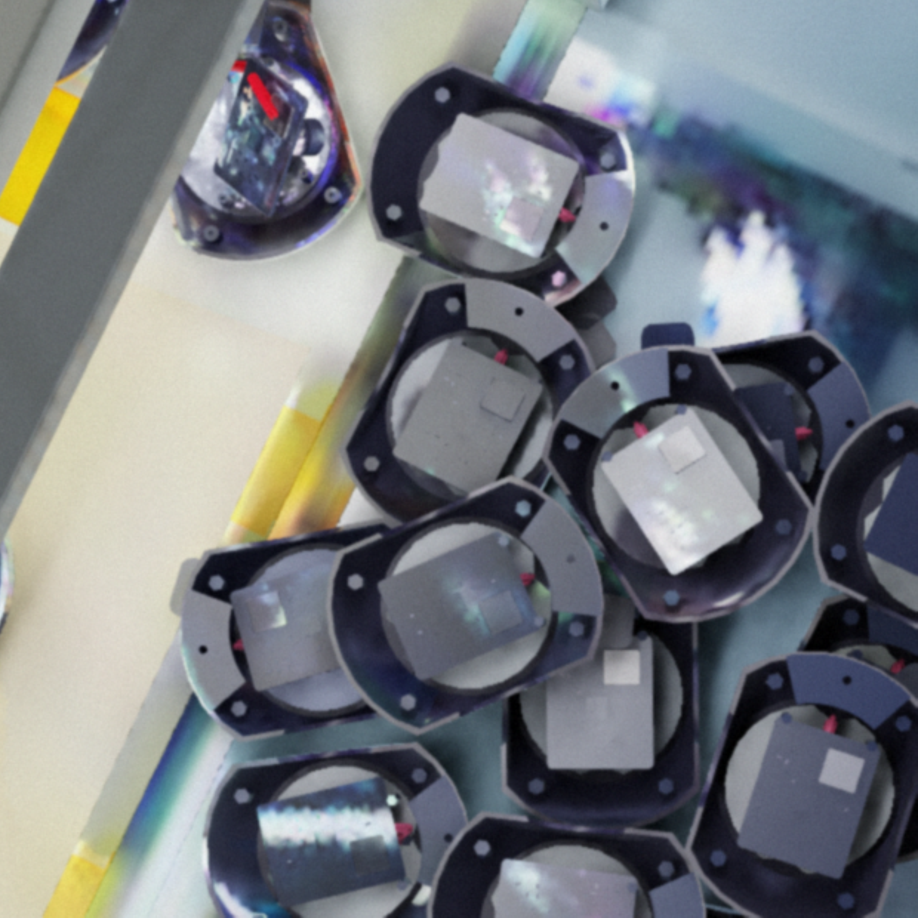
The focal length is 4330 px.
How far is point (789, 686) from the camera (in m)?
1.64
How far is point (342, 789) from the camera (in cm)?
167.9
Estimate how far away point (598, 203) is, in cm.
167.0
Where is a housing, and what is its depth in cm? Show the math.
Pixel: (705, 553)
Endpoints: (601, 367), (753, 601)
Size in the image = sqrt((753 - 601)^2 + (601 - 367)^2) = 279 px
Physical size: about 10.5 cm
Distance from the camera = focal length * physical size / size in the image = 4330 * 10.5 / 279 = 163.0 cm
